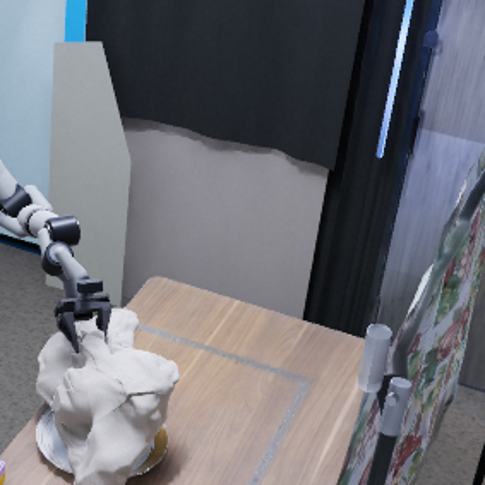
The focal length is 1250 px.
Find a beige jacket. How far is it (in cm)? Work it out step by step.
Position in the image: (103, 389)
Opposite edges: (54, 427), (179, 378)
Apparent span = sqrt((179 - 54)^2 + (427 - 378)^2) = 134 px
Actual span: about 26.0 cm
Distance from the camera = focal length * actual span / apparent span = 1250 * 26.0 / 134 = 242.5 cm
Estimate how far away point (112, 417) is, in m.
2.333
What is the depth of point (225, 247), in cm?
423.1
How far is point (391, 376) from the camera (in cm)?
126.9
